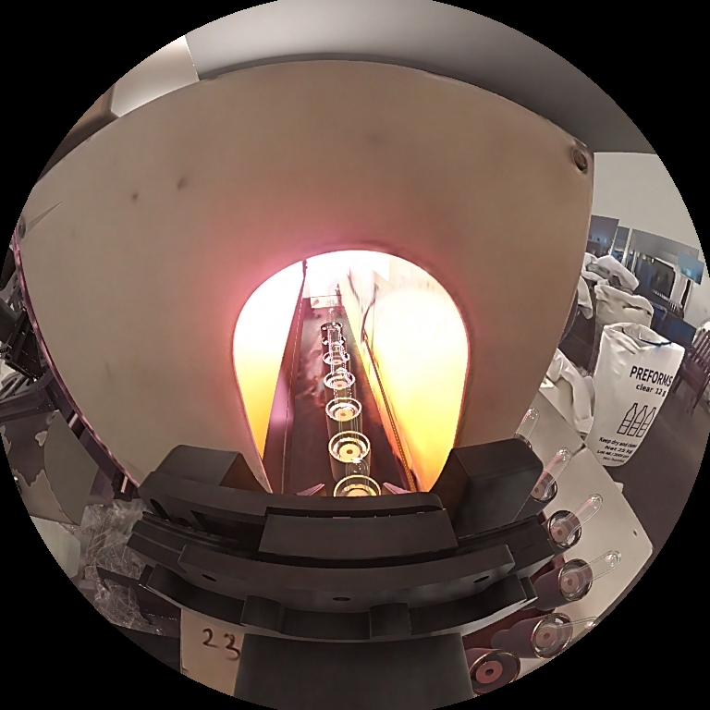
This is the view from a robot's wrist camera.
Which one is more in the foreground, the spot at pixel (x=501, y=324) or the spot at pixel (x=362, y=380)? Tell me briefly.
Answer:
The spot at pixel (x=501, y=324) is closest.
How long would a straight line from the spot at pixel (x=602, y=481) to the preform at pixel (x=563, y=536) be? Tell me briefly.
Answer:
About 0.18 metres, straight-line.
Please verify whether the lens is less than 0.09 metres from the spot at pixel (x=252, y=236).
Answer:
yes
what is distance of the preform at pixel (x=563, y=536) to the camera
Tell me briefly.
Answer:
About 0.11 metres.
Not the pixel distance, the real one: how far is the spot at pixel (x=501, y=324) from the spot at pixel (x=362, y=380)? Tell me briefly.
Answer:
They're about 0.41 metres apart.
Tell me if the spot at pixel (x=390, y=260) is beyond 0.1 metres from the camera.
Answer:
yes
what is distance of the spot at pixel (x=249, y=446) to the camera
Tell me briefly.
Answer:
Maybe 0.11 metres.
